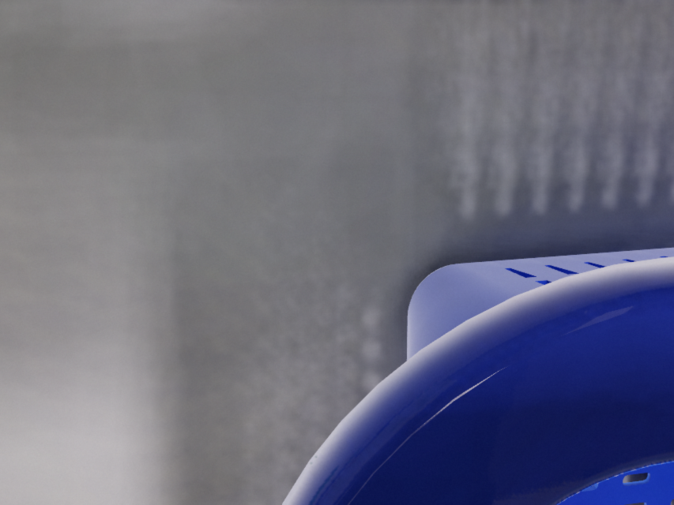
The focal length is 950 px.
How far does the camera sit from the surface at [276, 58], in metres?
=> 0.172
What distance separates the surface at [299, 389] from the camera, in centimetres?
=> 19.6
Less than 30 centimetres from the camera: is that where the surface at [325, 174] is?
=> yes
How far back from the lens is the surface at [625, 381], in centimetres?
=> 7.5
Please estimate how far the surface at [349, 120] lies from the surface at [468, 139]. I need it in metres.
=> 0.024
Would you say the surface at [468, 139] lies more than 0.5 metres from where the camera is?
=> no
